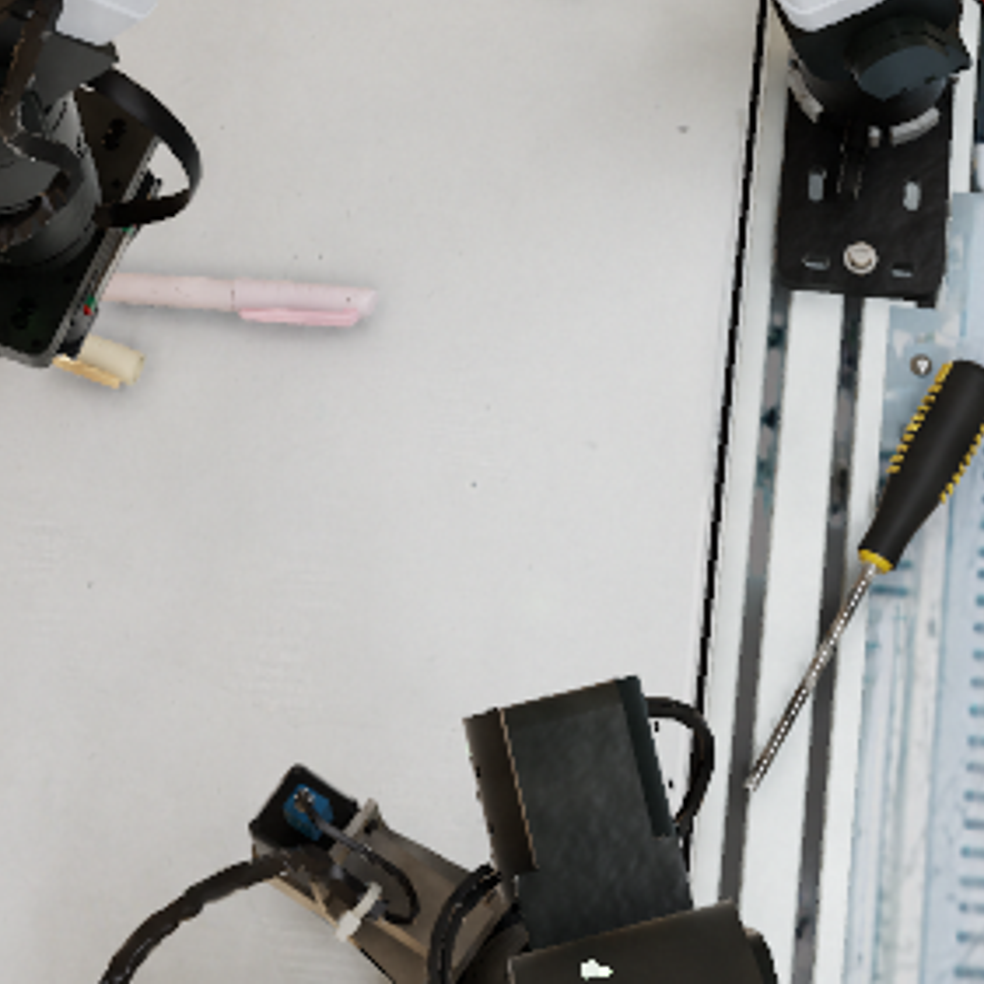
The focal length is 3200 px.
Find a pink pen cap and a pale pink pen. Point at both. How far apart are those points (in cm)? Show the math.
Pink pen cap: at (302, 306), depth ≈ 127.4 cm
Pale pink pen: at (215, 292), depth ≈ 127.2 cm
Offset in the image plane ≈ 3.5 cm
Depth offset = 127.4 - 127.2 = 0.2 cm
Straight-line distance = sqrt(offset in the image plane^2 + depth offset^2) = sqrt(3.5^2 + 0.2^2) = 3.5 cm
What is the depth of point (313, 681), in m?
1.23
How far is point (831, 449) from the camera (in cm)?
128.4
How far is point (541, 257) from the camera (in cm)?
130.6
